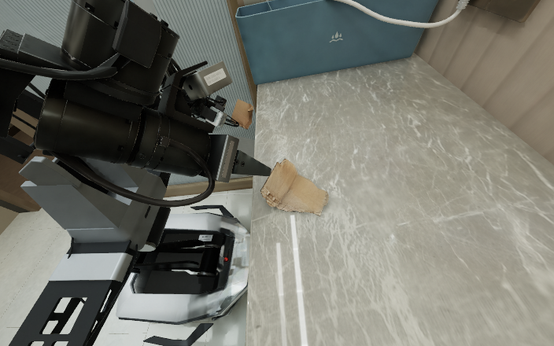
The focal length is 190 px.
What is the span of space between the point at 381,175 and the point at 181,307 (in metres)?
0.936

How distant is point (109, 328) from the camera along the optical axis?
0.980 m

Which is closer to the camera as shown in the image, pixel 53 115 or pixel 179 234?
pixel 53 115

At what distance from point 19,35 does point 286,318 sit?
34.3 cm

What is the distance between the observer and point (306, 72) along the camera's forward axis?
608mm

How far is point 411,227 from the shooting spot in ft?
0.941

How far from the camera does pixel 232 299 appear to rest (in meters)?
0.787

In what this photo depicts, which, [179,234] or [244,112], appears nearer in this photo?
[244,112]

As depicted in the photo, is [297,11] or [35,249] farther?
[35,249]

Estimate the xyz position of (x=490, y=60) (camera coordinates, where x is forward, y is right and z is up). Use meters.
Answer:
(0.403, 0.436, 0.227)

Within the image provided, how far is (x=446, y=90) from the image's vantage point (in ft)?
1.568

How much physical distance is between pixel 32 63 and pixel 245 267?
2.970ft

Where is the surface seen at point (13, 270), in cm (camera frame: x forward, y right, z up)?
(126.1, -182.9, -68.0)

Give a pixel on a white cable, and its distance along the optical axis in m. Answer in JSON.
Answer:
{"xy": [344, 0], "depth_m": 0.457}

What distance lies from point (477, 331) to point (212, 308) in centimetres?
85.1

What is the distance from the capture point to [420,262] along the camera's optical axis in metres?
0.257

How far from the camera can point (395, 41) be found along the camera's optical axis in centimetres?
56.0

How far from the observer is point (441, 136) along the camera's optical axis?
1.278ft
